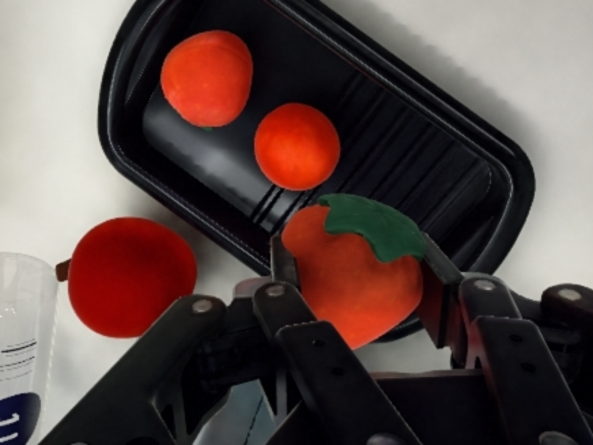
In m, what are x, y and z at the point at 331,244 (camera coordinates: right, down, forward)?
(0.010, 0.006, 0.146)

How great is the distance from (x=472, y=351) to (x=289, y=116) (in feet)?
0.61

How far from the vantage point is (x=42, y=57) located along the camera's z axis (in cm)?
32.2

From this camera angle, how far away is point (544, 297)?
0.416 ft

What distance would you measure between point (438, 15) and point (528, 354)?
0.756ft

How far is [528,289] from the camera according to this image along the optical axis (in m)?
0.32

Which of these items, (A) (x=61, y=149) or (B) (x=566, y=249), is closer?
(B) (x=566, y=249)

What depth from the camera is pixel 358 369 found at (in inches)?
3.57

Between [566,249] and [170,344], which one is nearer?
[170,344]

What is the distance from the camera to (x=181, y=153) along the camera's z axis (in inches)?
12.87

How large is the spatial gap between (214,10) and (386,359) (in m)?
0.26

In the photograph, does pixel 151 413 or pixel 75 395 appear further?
pixel 75 395

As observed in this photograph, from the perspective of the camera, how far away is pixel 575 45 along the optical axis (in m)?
0.27

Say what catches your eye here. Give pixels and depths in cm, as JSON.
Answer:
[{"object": "clear plastic bottle", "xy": [17, 290], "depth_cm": 33.3}, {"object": "red fruit", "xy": [110, 294], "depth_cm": 28.0}]

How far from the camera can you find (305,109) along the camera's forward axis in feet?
0.91

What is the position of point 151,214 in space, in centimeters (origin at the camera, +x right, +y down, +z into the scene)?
(-10.4, -0.6, 34.8)

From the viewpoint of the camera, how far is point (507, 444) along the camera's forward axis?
81 mm

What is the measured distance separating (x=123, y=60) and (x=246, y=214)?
0.12 metres
